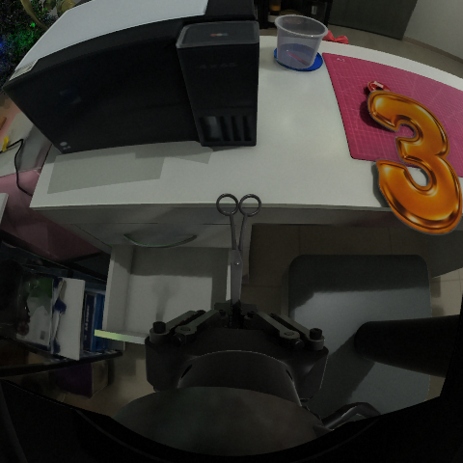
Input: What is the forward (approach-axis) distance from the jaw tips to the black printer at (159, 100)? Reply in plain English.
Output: Depth-wise, along the approach, the black printer at (159, 100) lies in front of the fingers by 7.1 centimetres.
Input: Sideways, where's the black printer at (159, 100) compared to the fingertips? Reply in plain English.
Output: The lateral move that lines the hand up with the black printer at (159, 100) is 9.7 centimetres to the left.
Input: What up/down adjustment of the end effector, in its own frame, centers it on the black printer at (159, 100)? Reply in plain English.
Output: Looking through the wrist camera, the vertical separation between the gripper's forward line and the black printer at (159, 100) is 23.2 centimetres up.
